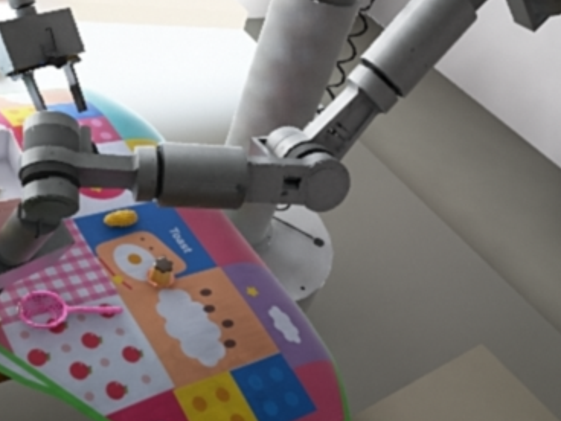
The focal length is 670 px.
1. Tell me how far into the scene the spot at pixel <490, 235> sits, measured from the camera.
approximately 2453 millimeters
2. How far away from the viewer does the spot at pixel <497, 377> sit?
approximately 1298 millimeters
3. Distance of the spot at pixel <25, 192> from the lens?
approximately 660 millimeters
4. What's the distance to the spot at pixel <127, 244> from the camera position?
approximately 1158 millimeters
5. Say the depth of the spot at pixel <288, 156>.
approximately 818 millimeters
